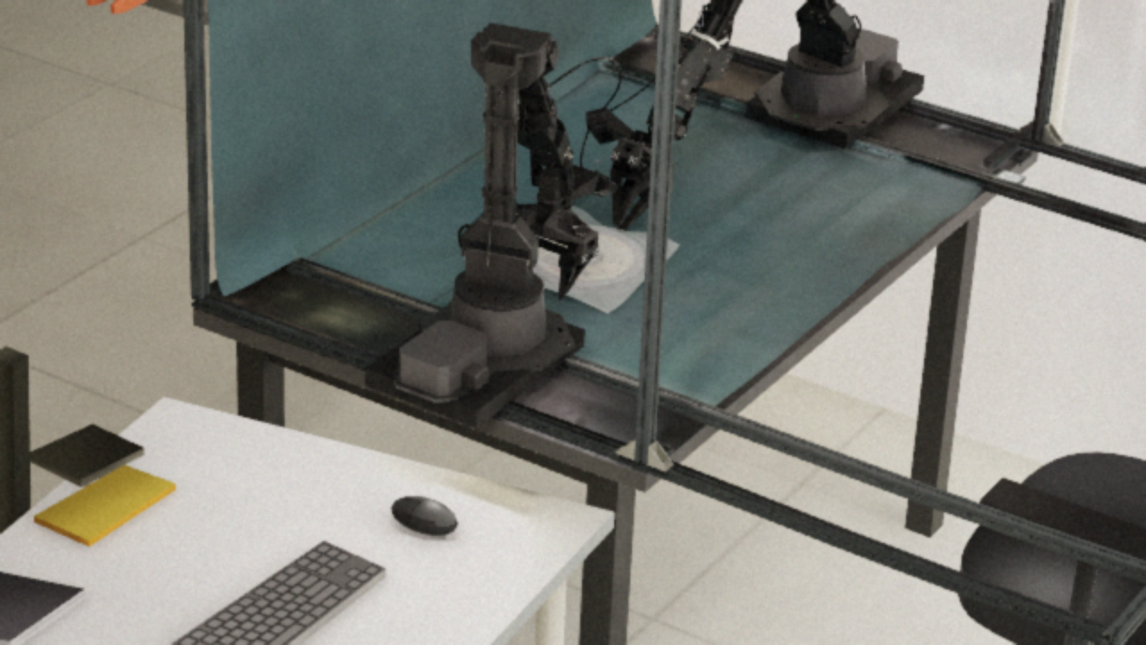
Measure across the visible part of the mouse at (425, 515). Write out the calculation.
Physical size: about 9.2 cm
Edge pixels: (392, 504), (457, 526)
Apparent size = sqrt((457 - 392)^2 + (526 - 504)^2) = 69 px
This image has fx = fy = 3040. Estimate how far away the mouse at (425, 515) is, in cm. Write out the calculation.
Distance from the camera = focal length * physical size / apparent size = 3040 * 9.2 / 69 = 405.3 cm
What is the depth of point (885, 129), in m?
4.934
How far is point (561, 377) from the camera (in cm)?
422.2
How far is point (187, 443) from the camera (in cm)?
407.0
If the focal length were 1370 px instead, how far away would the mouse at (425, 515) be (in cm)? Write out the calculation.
Distance from the camera = focal length * physical size / apparent size = 1370 * 9.2 / 69 = 182.7 cm
